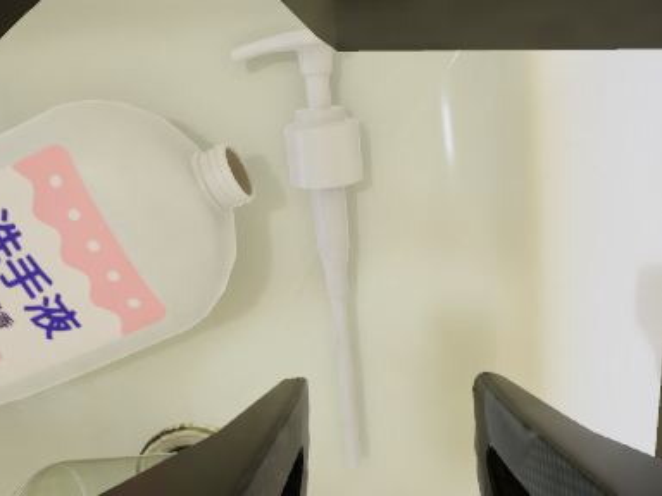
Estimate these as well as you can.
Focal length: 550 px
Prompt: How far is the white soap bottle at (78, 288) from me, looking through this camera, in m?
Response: 0.19 m

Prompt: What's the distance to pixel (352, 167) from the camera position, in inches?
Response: 8 in

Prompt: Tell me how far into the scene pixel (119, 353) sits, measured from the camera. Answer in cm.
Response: 21 cm

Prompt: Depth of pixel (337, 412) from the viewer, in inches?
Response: 11 in

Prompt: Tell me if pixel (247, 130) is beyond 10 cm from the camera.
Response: yes

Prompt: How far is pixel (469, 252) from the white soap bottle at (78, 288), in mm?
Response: 146 mm

